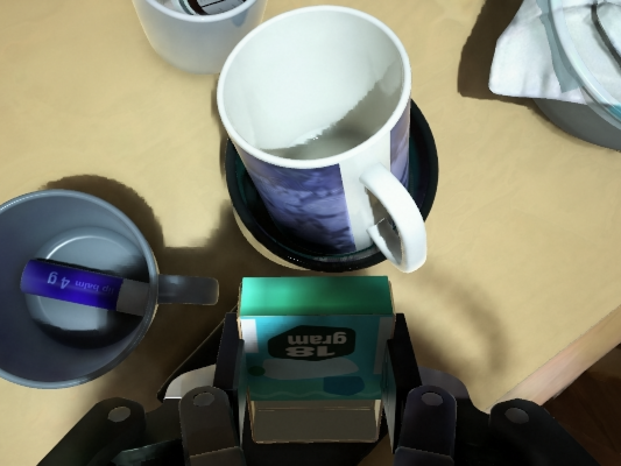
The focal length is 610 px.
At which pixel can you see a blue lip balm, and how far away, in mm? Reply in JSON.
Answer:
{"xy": [80, 286], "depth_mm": 332}

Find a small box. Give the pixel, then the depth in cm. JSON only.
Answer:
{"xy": [332, 386], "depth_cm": 18.9}

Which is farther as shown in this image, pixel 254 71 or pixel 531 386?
pixel 531 386

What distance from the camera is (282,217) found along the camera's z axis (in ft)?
0.929

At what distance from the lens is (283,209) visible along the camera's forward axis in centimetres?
27.0

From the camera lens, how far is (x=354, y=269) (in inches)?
11.33

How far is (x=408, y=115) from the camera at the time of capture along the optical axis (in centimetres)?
24.4

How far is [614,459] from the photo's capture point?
471mm

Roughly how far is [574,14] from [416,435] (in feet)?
0.903

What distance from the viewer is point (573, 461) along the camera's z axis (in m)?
0.128

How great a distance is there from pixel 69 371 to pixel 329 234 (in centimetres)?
13.8

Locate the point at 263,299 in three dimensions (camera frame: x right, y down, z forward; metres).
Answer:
(-0.013, 0.019, 0.170)

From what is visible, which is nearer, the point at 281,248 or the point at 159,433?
the point at 159,433

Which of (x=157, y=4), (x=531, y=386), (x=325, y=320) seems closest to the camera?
(x=325, y=320)

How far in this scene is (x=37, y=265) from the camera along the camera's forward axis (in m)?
0.333

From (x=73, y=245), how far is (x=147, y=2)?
0.144 m

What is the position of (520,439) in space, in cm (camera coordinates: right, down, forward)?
(4.6, 4.5, 13.4)

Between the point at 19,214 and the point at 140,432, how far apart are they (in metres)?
0.183

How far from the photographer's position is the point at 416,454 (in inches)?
4.89
